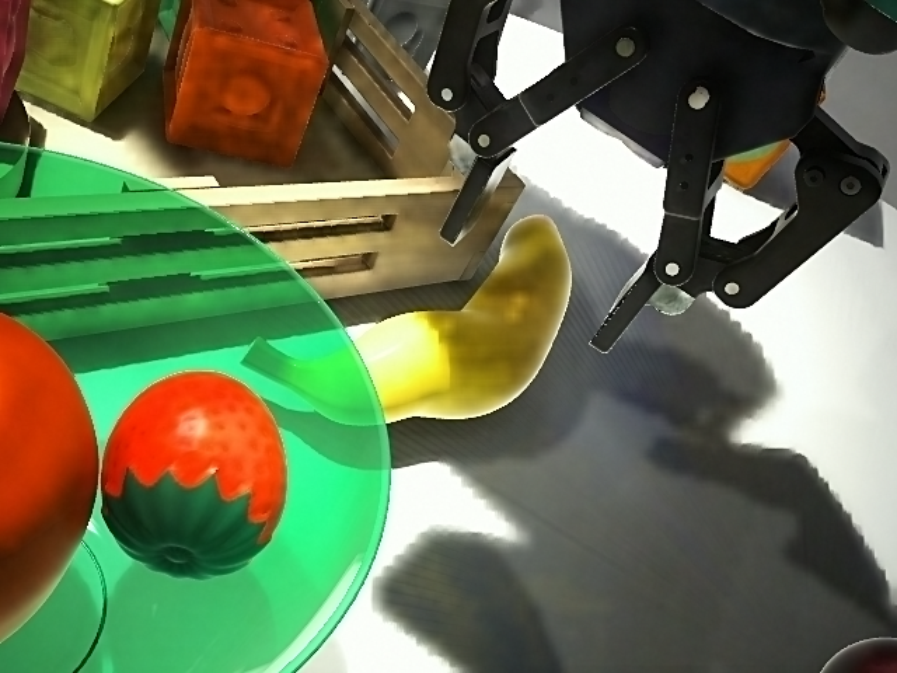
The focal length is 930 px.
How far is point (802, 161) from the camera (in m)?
0.261
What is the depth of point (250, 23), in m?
0.376
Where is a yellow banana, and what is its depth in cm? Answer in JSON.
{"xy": [471, 383], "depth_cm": 31.3}
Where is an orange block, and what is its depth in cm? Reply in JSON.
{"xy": [234, 75], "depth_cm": 36.7}
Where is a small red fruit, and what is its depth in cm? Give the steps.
Location: (160, 488)
Opposite edges: (194, 370), (194, 580)
Apparent span = 580 - 370 = 210 px
True span ≈ 4.8 cm
Distance = focal length * true span / apparent span = 930 * 4.8 / 210 = 21.3 cm
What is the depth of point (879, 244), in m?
0.644
